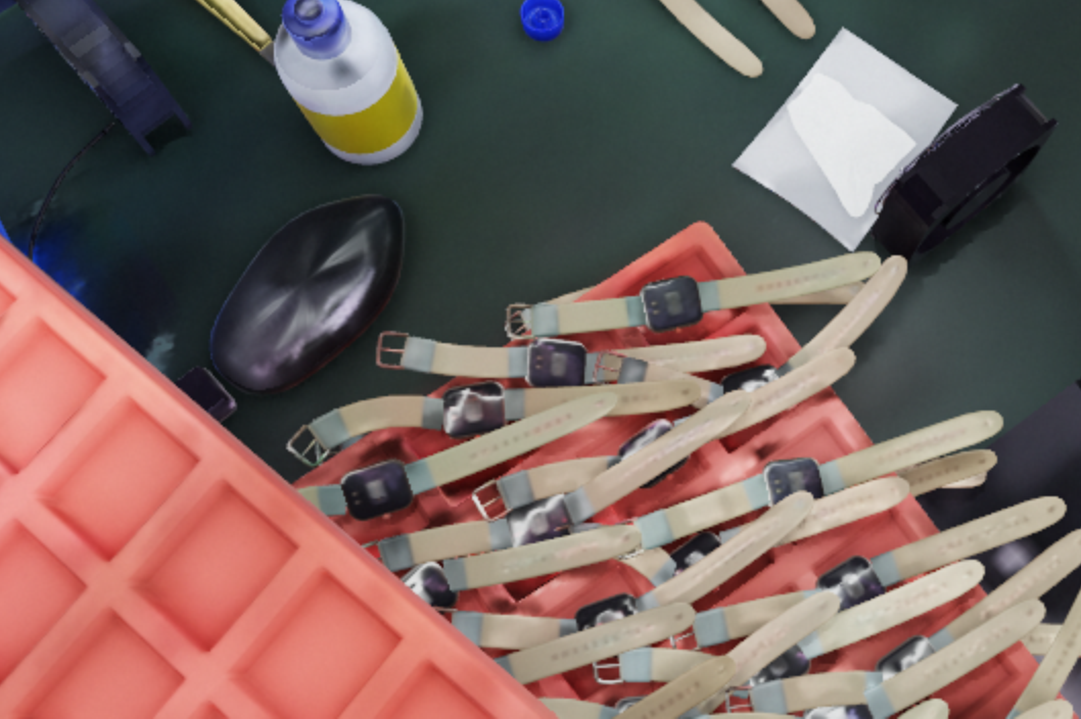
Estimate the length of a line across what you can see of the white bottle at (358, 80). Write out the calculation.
True span ≈ 7.8 cm
Endpoints: (300, 110), (402, 59)
Span in the image = sqrt((402 - 300)^2 + (110 - 59)^2) = 114 px
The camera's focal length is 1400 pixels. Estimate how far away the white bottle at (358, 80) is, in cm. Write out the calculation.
Distance from the camera = focal length * true span / span in the image = 1400 * 7.8 / 114 = 95.8 cm
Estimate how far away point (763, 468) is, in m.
0.92
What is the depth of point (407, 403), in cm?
91.5
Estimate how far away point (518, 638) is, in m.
0.88
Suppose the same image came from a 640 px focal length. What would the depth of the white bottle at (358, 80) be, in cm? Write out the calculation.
Distance from the camera = focal length * true span / span in the image = 640 * 7.8 / 114 = 43.8 cm
